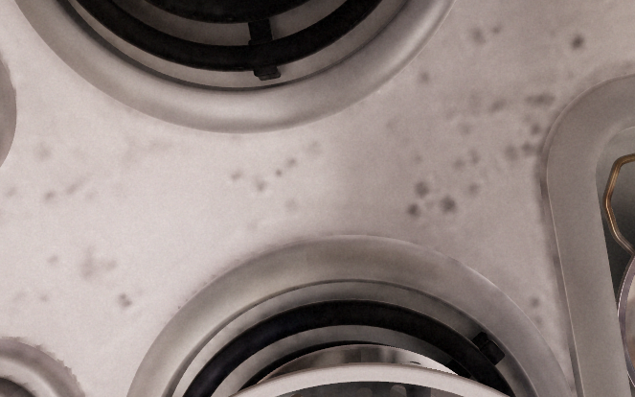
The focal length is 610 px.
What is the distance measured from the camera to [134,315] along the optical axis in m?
0.182

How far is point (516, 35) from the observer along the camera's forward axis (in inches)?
6.65

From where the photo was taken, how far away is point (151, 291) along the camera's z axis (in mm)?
181

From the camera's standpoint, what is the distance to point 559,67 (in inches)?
6.66

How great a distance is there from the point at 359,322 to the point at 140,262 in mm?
67

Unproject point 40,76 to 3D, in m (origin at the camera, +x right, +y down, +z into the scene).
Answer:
(-0.078, -0.035, 0.177)

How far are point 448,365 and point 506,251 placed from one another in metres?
0.037

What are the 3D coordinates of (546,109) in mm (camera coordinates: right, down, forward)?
(66, -25, 170)

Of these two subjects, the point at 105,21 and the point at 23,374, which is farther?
the point at 23,374

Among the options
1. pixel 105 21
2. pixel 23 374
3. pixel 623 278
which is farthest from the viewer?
pixel 623 278

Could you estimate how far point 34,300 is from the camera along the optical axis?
183 millimetres

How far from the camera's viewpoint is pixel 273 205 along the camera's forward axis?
17.7cm

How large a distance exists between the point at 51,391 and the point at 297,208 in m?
0.087

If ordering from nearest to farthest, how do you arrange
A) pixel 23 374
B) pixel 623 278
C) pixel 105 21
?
pixel 105 21, pixel 23 374, pixel 623 278

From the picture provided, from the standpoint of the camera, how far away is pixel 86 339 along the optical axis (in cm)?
18.3

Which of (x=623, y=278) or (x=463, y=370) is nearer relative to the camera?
(x=463, y=370)

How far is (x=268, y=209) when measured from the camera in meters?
0.177

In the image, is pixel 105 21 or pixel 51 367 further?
pixel 51 367

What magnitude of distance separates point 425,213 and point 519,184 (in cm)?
2.8

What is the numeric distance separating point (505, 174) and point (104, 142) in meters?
0.115

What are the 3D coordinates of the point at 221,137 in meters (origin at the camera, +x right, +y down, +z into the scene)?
(-0.027, -0.017, 0.176)

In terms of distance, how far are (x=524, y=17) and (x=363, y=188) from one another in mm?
66

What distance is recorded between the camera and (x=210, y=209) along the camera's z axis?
0.178 m
